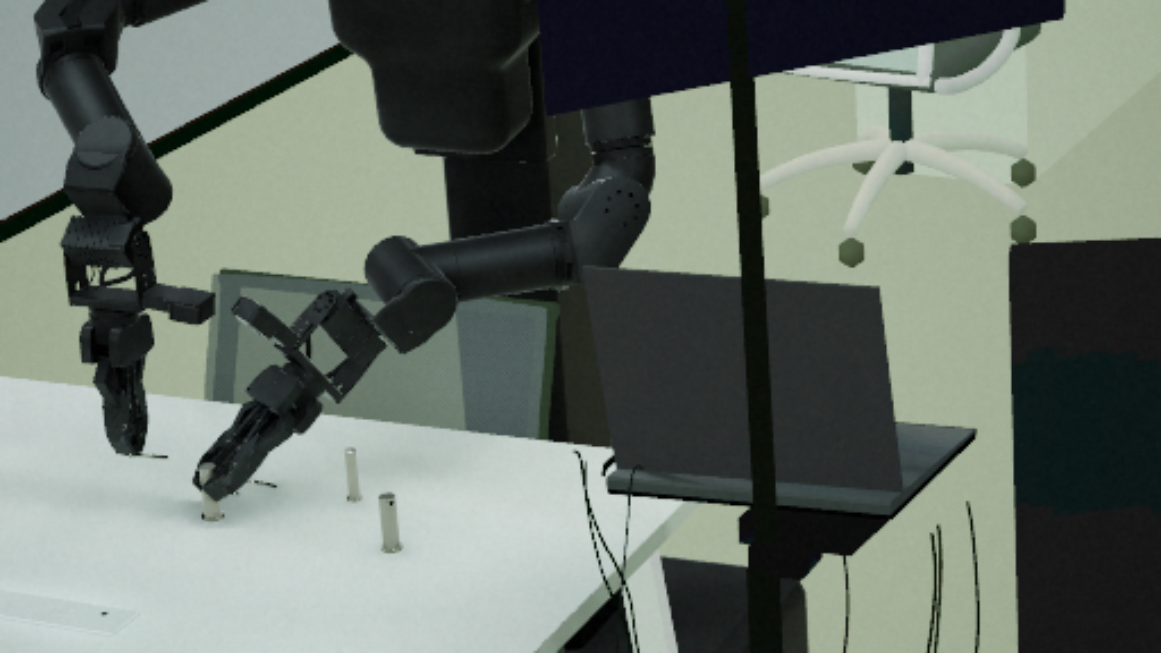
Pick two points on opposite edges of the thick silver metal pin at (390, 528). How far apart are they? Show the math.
True span ≈ 7.0 cm
Opposite edges: (388, 492), (392, 552)
Span in the image = √((392 − 388)² + (552 − 492)²) = 60 px
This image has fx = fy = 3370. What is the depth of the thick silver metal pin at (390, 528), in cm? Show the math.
Distance = focal length × true span ÷ span in the image = 3370 × 7.0 ÷ 60 = 393.2 cm
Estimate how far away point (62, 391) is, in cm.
430.4
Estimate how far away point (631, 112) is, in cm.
400.1
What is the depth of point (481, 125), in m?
4.156
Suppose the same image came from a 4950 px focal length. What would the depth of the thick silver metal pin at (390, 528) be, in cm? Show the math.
Distance = focal length × true span ÷ span in the image = 4950 × 7.0 ÷ 60 = 577.5 cm
